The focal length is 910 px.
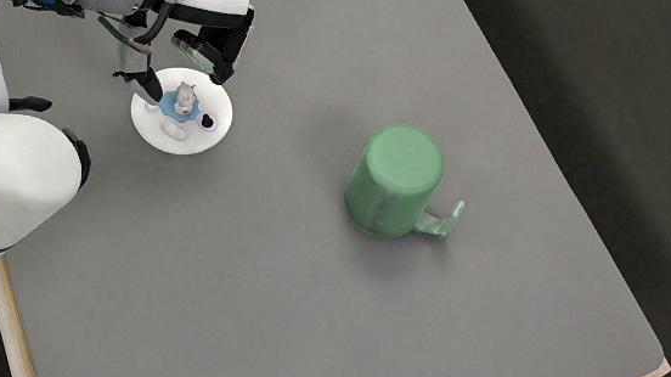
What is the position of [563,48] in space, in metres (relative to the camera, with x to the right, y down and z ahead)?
(0.325, -0.200, 1.288)

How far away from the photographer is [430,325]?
92.3 cm

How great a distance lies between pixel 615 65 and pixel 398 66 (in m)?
0.326

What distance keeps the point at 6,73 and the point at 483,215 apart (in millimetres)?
535

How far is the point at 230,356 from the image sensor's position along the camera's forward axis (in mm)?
873

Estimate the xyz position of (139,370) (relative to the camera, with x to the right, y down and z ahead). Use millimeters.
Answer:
(-184, 170, 852)

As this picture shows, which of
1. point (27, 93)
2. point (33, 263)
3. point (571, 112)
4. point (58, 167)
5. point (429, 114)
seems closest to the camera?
point (58, 167)

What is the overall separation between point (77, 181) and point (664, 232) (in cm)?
84.9

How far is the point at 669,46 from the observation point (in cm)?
108.7

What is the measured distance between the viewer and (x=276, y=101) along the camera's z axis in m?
1.007

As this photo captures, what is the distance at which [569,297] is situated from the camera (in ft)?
3.162

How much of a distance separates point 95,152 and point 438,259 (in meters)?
0.376

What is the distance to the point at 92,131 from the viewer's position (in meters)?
0.951

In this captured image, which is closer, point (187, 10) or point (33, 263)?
point (187, 10)

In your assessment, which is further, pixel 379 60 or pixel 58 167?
pixel 379 60

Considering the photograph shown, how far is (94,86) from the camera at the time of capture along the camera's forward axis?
97.5 centimetres

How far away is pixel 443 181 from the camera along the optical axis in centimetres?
99.9

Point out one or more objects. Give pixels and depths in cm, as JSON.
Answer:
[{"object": "green cup", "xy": [382, 197], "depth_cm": 88.3}]
